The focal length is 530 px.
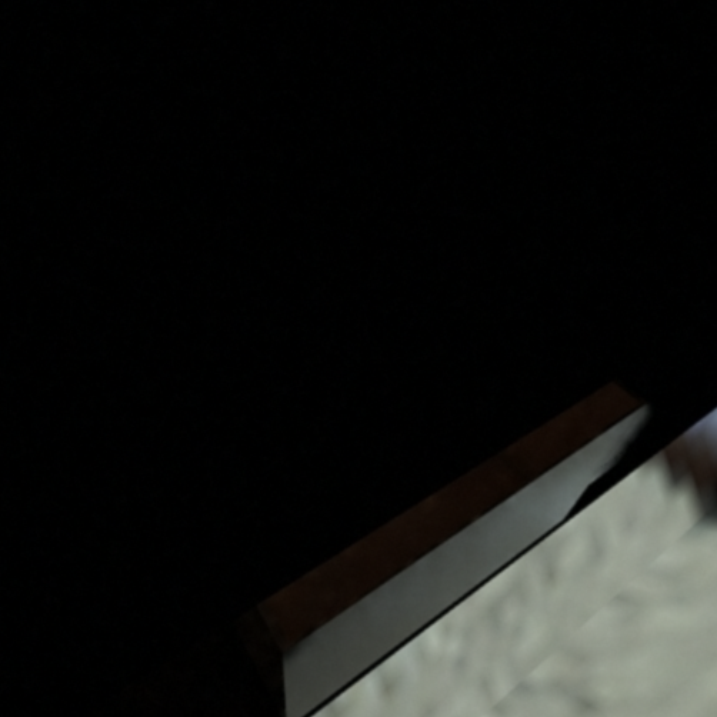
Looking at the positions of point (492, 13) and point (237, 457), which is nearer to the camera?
point (492, 13)

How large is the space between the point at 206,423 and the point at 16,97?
0.672 feet

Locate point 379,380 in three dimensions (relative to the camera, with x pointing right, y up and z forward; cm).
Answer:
(1.6, -1.8, 42.8)

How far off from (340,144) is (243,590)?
44.2 cm

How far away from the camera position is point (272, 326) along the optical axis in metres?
0.31

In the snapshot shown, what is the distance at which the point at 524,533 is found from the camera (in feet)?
4.20

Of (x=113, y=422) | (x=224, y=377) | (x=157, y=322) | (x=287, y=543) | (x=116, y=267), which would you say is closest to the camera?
(x=116, y=267)

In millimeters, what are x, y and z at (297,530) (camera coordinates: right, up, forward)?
(-60, -169, 513)

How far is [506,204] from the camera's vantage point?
38.3 centimetres

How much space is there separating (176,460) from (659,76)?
43.4 centimetres

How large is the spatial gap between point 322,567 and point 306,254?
3.878 ft

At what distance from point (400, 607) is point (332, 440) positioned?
69.1 cm

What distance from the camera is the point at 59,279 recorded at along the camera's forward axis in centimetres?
21.8

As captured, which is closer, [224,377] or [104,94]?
[104,94]

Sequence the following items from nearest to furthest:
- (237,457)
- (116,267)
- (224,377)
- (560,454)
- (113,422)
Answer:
(116,267) → (113,422) → (224,377) → (237,457) → (560,454)

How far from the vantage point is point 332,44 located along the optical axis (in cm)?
23.0

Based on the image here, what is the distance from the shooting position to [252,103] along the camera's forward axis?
0.22 metres

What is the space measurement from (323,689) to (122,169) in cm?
112.4

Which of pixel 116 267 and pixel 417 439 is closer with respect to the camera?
pixel 116 267

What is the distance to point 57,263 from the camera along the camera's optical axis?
21.4 centimetres

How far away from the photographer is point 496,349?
52.6 centimetres

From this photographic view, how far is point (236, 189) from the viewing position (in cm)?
24.3

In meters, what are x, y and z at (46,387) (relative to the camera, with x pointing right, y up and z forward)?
(-0.149, -0.014, 0.246)
